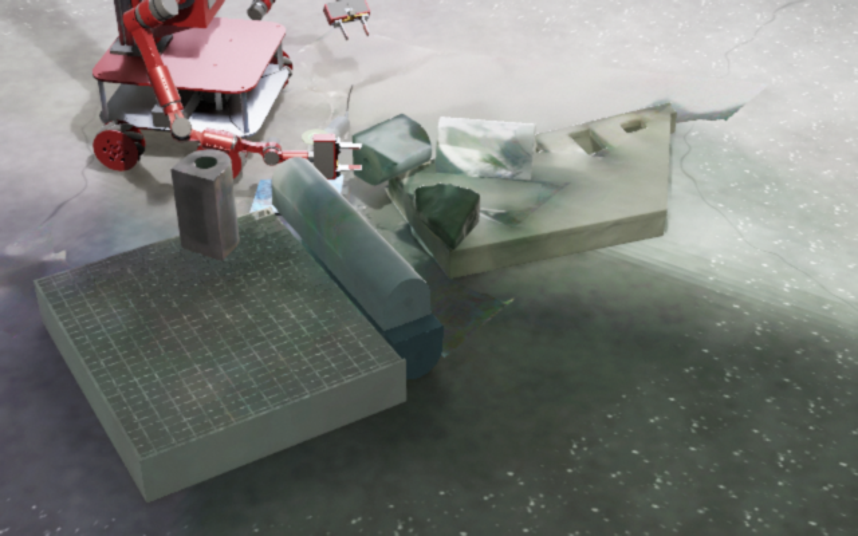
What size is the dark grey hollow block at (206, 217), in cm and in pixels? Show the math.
Real size ≈ 33.5 cm
Opposite edges: (199, 150), (211, 257)
Size in pixels = √((211 − 199)² + (257 − 150)²) = 108 px
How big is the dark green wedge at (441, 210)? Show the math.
Real size ≈ 17.6 cm
Opposite edges: (427, 227), (463, 187)
Size in pixels = √((463 − 427)² + (227 − 187)²) = 54 px
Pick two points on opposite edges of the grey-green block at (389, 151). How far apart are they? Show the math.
Real size ≈ 19.8 cm
Opposite edges: (377, 123), (399, 174)
Size in pixels = √((399 − 377)² + (174 − 123)²) = 56 px
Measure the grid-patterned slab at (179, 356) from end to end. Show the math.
Real size ≈ 81.3 cm
Opposite edges: (84, 394), (342, 292)
Size in pixels = √((342 − 84)² + (394 − 292)²) = 277 px
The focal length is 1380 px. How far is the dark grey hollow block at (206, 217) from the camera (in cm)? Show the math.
Depth = focal length × real size ÷ size in pixels = 1380 × 33.5 ÷ 108 = 428.1 cm
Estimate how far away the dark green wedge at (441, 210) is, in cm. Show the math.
Depth = focal length × real size ÷ size in pixels = 1380 × 17.6 ÷ 54 = 449.8 cm
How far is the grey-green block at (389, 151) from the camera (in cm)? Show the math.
Depth = focal length × real size ÷ size in pixels = 1380 × 19.8 ÷ 56 = 487.9 cm
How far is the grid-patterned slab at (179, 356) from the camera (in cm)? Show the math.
Depth = focal length × real size ÷ size in pixels = 1380 × 81.3 ÷ 277 = 405.0 cm
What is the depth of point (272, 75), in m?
5.23
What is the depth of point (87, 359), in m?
3.92
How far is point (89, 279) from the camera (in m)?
4.21
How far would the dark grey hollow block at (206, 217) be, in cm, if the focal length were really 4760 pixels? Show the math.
Depth = focal length × real size ÷ size in pixels = 4760 × 33.5 ÷ 108 = 1476.5 cm
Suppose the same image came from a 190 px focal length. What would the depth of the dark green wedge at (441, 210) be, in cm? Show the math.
Depth = focal length × real size ÷ size in pixels = 190 × 17.6 ÷ 54 = 61.9 cm
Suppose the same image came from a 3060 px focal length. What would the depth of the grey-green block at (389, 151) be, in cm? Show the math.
Depth = focal length × real size ÷ size in pixels = 3060 × 19.8 ÷ 56 = 1081.9 cm
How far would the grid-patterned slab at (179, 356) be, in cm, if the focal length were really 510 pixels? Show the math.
Depth = focal length × real size ÷ size in pixels = 510 × 81.3 ÷ 277 = 149.7 cm
